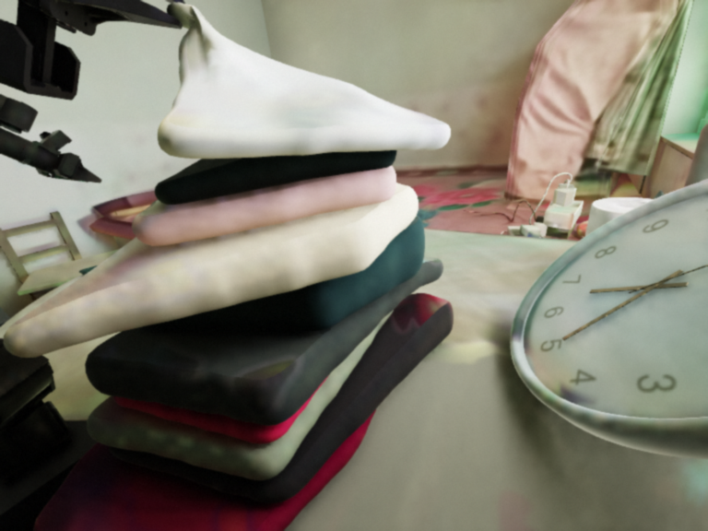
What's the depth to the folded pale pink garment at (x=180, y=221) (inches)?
about 8.5 in
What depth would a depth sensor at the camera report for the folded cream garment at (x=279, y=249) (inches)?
about 7.9 in
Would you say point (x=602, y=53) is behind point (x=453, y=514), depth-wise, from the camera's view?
yes
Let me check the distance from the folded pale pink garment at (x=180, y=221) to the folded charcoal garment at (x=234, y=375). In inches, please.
about 4.5 in
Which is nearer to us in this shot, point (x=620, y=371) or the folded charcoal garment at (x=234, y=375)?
the folded charcoal garment at (x=234, y=375)
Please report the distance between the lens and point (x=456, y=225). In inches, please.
about 47.1 in
